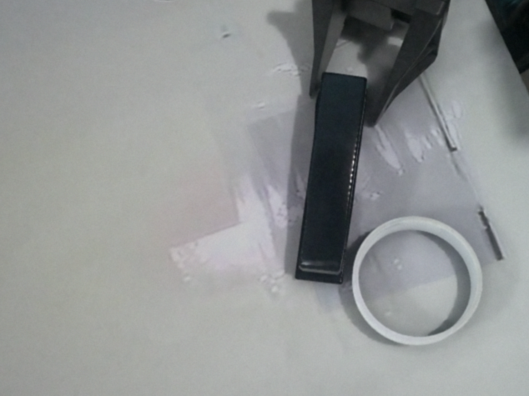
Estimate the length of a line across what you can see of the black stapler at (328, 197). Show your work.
Real size ≈ 16.2 cm
Edges: (318, 282), (344, 74)
Apparent size = √((344 - 318)² + (282 - 74)²) = 210 px
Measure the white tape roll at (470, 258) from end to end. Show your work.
Real size ≈ 9.7 cm
Edges: (352, 280), (482, 280)
Apparent size = 482 - 352 = 130 px
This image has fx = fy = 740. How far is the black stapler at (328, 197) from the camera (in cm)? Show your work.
Distance from the camera = focal length × real size / apparent size = 740 × 16.2 / 210 = 57.1 cm
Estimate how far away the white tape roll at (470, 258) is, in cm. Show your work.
Distance from the camera = focal length × real size / apparent size = 740 × 9.7 / 130 = 55.2 cm
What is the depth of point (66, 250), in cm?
60.1
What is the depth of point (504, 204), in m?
0.600
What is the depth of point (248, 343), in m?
0.579
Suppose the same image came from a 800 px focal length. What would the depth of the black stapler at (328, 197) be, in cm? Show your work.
Distance from the camera = focal length × real size / apparent size = 800 × 16.2 / 210 = 61.7 cm
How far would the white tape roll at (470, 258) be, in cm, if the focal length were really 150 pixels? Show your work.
Distance from the camera = focal length × real size / apparent size = 150 × 9.7 / 130 = 11.2 cm
